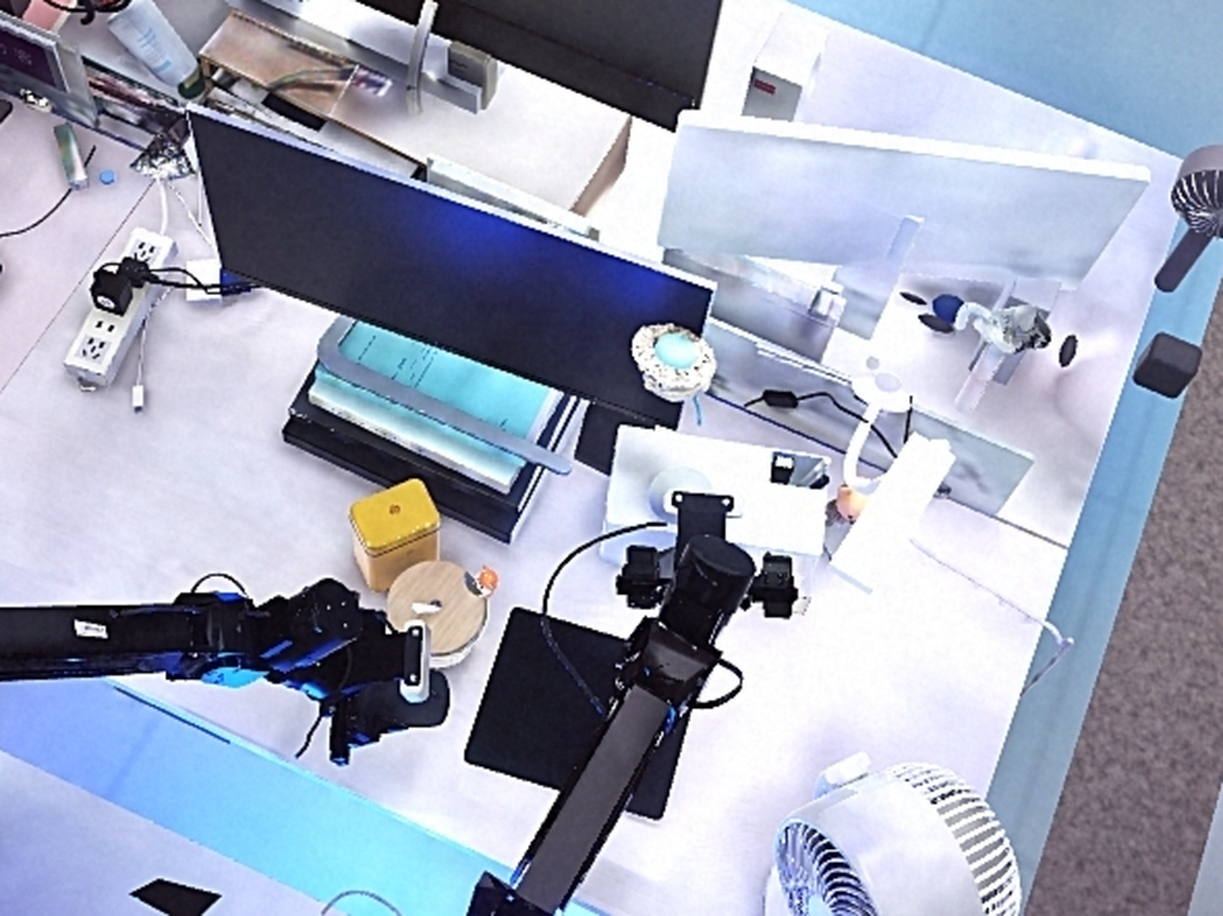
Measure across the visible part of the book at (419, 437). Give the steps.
Physical size ≈ 24.9 cm
Endpoints: (310, 388), (514, 480)
Size in pixels = √((514 − 310)² + (480 − 388)²) = 224 px
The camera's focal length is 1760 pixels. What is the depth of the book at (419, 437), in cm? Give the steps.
Distance = focal length × physical size / size in pixels = 1760 × 24.9 / 224 = 195.6 cm
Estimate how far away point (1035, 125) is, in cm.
230.0
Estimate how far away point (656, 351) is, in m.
1.62
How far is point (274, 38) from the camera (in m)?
2.10
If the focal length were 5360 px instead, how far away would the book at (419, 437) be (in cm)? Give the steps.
Distance = focal length × physical size / size in pixels = 5360 × 24.9 / 224 = 595.8 cm
